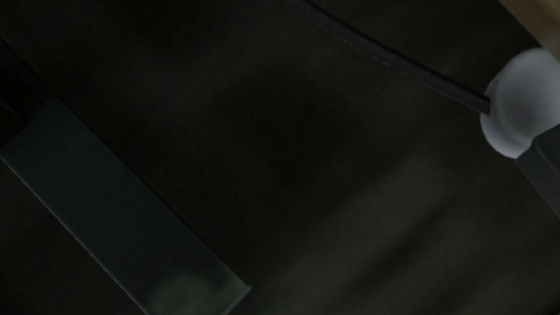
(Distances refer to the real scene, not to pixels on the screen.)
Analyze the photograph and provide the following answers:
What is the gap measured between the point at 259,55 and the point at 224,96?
7.2 centimetres

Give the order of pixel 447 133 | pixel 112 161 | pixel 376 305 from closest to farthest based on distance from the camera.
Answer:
pixel 112 161
pixel 376 305
pixel 447 133

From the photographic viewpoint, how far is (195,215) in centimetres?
71.8

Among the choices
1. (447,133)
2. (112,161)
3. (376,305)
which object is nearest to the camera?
(112,161)

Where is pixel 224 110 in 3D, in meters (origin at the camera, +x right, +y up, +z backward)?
(-0.069, 0.060, -0.755)

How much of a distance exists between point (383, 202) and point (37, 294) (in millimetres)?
406

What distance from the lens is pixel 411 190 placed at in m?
0.71

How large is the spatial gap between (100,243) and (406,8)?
491 mm

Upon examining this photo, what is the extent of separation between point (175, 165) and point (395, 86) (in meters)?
0.29

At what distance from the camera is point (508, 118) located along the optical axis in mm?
133

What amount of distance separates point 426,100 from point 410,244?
0.603ft

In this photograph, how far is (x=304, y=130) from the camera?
29.15 inches

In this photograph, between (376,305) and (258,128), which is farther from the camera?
(258,128)

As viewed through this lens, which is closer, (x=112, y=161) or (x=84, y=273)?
(x=112, y=161)

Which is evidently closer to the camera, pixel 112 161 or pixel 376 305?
pixel 112 161

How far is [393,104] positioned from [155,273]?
36.8 cm

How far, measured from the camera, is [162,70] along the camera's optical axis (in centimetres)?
77.6

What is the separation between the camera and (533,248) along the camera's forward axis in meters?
0.68

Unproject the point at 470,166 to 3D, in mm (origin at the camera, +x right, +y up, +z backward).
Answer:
(232, -11, -713)

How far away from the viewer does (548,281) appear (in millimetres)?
669

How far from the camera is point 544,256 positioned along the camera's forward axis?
0.68 meters

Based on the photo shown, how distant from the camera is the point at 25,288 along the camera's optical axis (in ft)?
2.32

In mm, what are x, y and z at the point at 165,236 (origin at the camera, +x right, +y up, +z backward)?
(-99, -68, -537)
